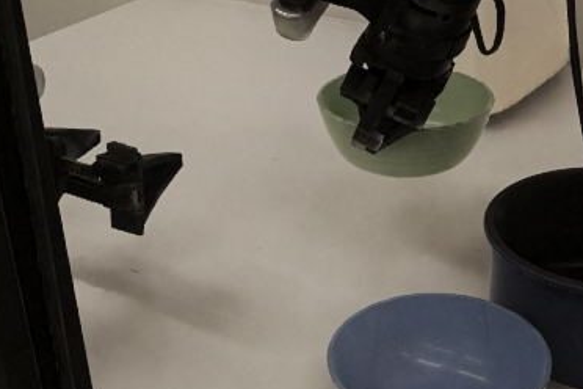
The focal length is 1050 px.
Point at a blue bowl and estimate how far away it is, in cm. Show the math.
Position in the image: (434, 355)
Edge pixels: (332, 379), (549, 379)
Apparent size = 549 - 332 = 217 px
Actual size ≈ 13.1 cm
Distance from the camera = focal length · actual size / apparent size = 1050 · 13.1 / 217 = 63.4 cm
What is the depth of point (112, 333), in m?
0.77
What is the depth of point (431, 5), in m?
0.62
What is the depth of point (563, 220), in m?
0.79
